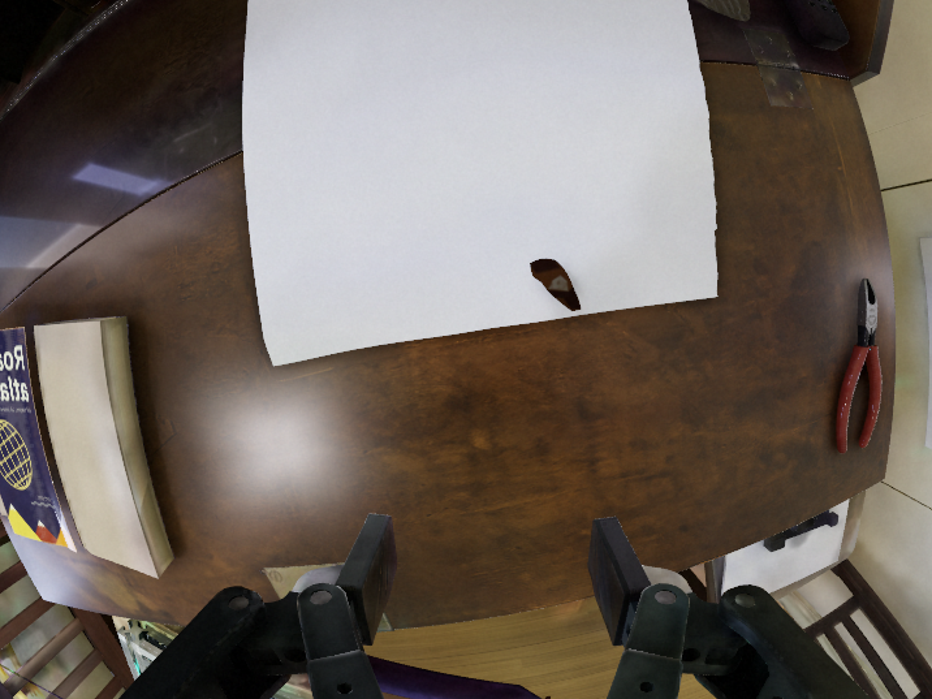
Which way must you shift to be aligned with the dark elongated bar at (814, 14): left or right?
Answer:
Right.
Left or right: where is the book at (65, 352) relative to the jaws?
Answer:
Left.
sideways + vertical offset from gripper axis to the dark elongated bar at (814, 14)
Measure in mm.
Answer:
Right: 226 millimetres, then up: 291 millimetres.
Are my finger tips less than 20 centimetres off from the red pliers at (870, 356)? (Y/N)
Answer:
N.
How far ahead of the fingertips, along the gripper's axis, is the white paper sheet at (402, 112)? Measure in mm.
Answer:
101 millimetres.
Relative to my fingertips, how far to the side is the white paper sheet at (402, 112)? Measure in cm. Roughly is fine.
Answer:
Left: 5 centimetres.
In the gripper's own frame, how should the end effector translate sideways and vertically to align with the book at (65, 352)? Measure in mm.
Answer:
Left: 292 millimetres, then up: 53 millimetres.
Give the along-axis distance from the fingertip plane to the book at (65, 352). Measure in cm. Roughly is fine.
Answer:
7 centimetres.
